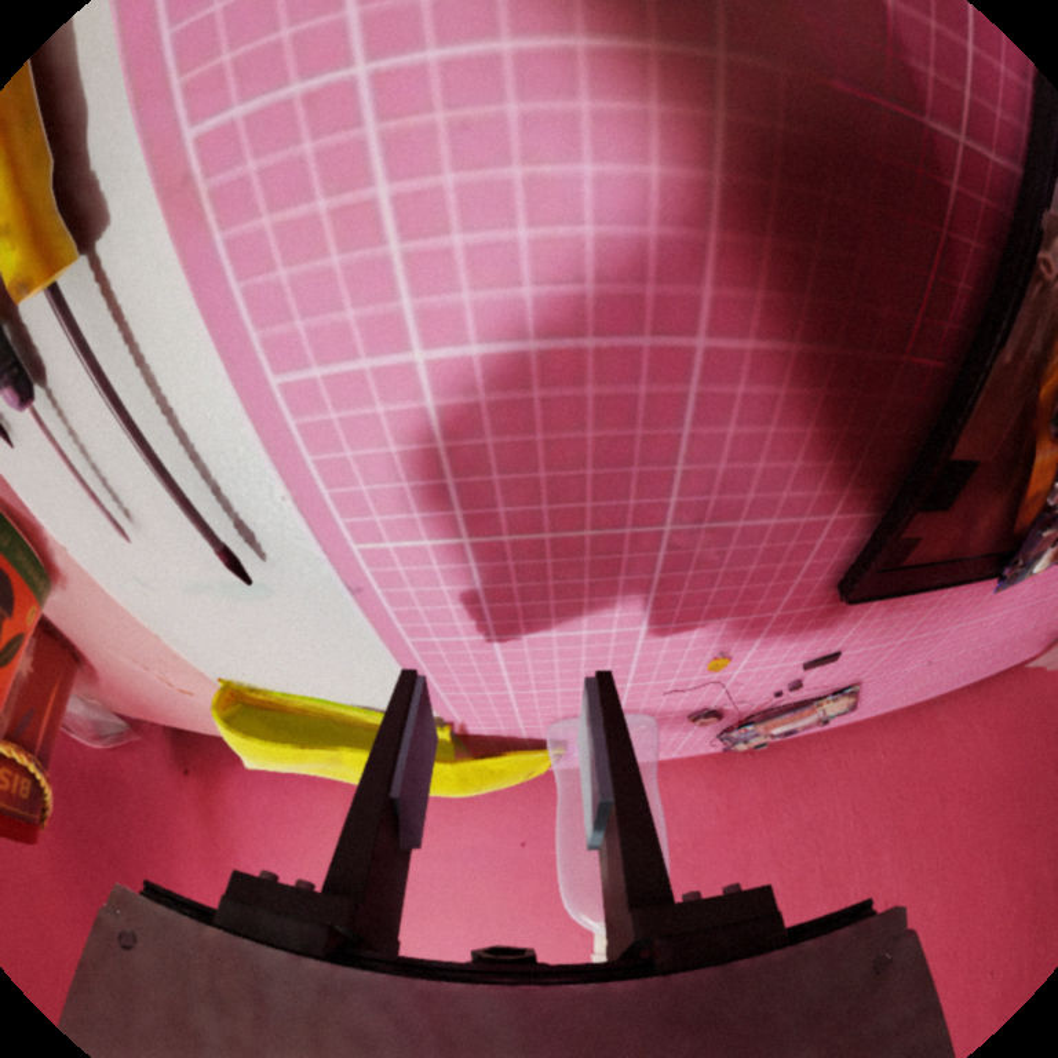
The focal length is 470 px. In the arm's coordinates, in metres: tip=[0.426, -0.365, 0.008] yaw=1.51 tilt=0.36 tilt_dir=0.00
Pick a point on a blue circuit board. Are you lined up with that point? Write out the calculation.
Blue circuit board: at (1029, 564)
Where the gripper would land: (507, 622)
Error right in the image ≈ 0.220 m
Error up in the image ≈ 0.028 m
Image right, in the arm's axes = (cos(yaw), sin(yaw)) = (cos(1.51), sin(1.51)) = (0.061, 0.998)
Image up, in the arm's axes = (-sin(yaw), cos(yaw)) = (-0.998, 0.061)
Move = error right × image right + error up × image up = 0.220 × (0.061, 0.998) + 0.028 × (-0.998, 0.061) = (-0.015, 0.221) m
New position = tip + move = (0.426, -0.365) + (-0.015, 0.221) = (0.411, -0.144) m
Distance to move = √((-0.015)² + 0.221²) = 0.222 m
Lined up (within 0.02 m)? 0.222 ≥ 0.02, so no
